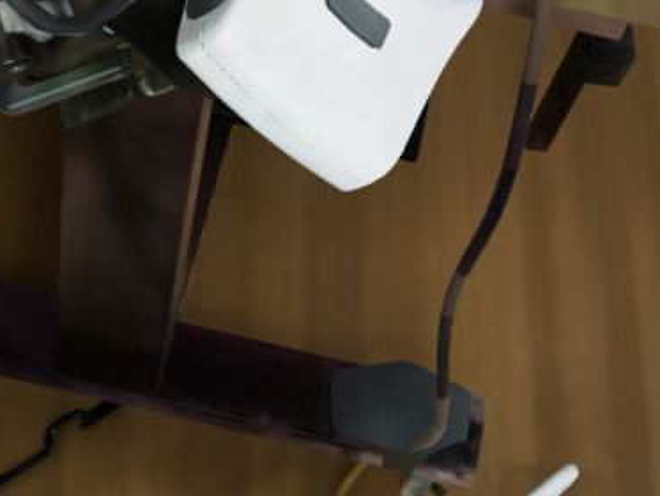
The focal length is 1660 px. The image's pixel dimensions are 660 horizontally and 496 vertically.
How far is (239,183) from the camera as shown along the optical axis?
5.252 ft

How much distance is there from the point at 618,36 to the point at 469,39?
83.8 centimetres

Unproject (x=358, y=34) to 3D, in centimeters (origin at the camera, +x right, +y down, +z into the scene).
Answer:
(0.7, -5.3, 41.3)

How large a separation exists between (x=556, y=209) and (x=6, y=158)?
0.539 metres

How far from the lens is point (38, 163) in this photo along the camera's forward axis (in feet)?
5.174

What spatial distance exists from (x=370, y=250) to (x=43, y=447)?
36.7 cm

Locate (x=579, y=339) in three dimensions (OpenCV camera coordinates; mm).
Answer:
(235, 86, 1574)

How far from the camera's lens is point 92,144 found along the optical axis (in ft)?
3.483

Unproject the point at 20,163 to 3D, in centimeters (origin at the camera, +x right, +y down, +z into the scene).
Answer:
(-29.6, -8.0, 157.4)

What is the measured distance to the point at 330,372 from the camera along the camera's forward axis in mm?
1412

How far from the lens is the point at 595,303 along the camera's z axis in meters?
1.595

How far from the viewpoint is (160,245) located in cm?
115.5

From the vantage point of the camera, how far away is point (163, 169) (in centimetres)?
107.0

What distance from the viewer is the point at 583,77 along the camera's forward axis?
1.355m

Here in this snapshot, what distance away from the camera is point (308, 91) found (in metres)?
0.403
